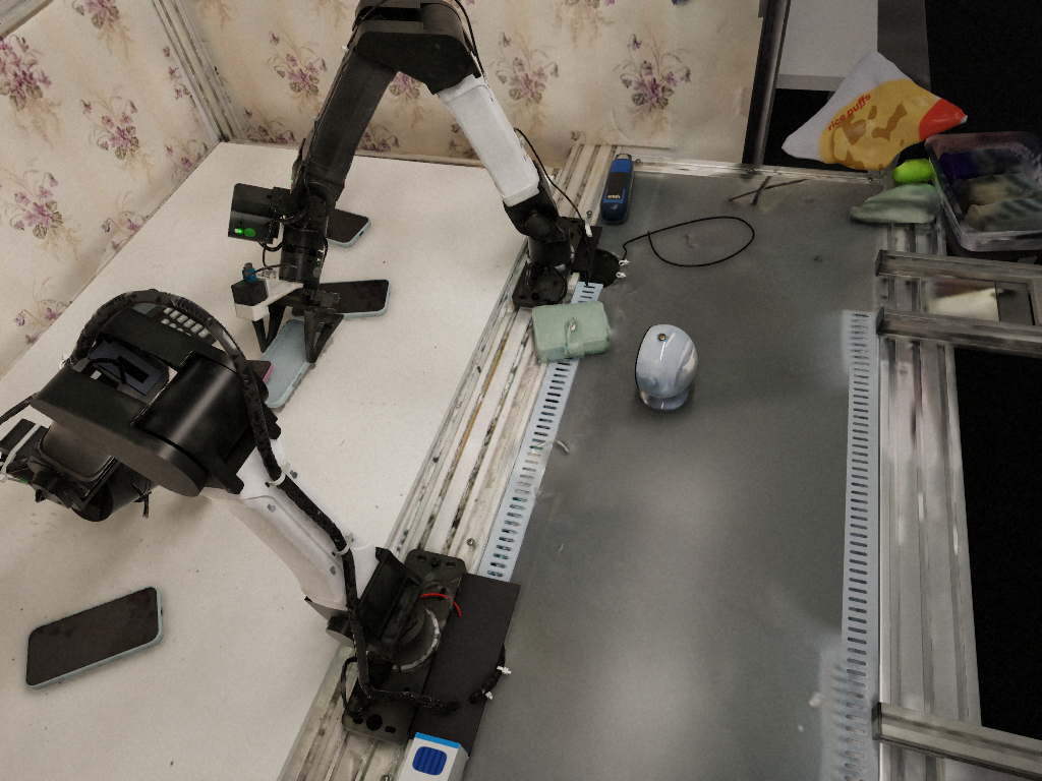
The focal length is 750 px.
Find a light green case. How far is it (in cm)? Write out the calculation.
Pixel: (575, 326)
Opposite edges: (534, 334), (607, 325)
Span in the image = sqrt((607 - 534)^2 + (334 - 325)^2) = 74 px
Real span ≈ 10.1 cm
Depth = focal length * real span / span in the image = 750 * 10.1 / 74 = 102.4 cm
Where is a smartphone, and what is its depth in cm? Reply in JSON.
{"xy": [114, 616], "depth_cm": 85.0}
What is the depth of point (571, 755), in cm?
72.1
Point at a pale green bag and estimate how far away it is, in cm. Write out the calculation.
Pixel: (909, 207)
Opposite edges: (862, 203), (941, 203)
Span in the image = 941 - 862 = 79 px
Real span ≈ 11.4 cm
Depth = focal length * real span / span in the image = 750 * 11.4 / 79 = 108.2 cm
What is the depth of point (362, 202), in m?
1.304
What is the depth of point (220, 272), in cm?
122.7
